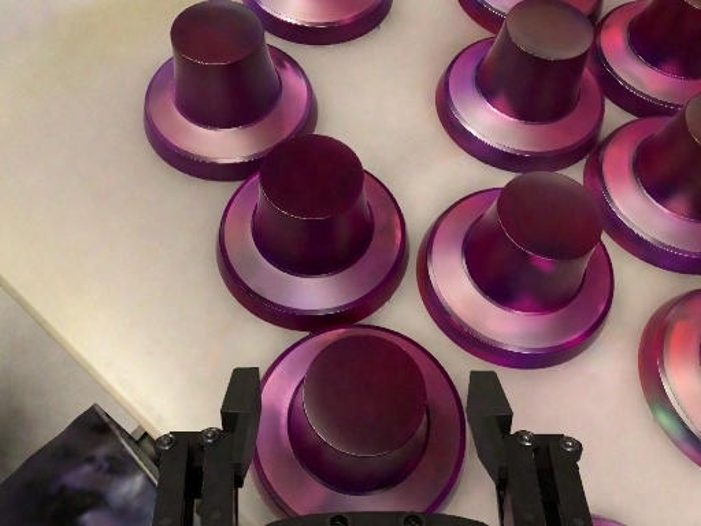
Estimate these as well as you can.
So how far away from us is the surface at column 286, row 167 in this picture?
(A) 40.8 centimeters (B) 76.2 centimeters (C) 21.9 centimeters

(C) 21.9 centimeters

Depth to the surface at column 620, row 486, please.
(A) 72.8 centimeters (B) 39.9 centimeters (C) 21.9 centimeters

(C) 21.9 centimeters

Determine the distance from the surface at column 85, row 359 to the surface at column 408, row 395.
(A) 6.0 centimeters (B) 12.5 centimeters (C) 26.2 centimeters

(B) 12.5 centimeters

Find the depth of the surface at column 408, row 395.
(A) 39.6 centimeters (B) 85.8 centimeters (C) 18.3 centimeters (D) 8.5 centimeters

(C) 18.3 centimeters

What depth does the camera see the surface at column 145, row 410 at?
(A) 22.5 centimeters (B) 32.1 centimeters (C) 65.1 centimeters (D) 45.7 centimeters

(A) 22.5 centimeters

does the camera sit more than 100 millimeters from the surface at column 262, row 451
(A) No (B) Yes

(B) Yes

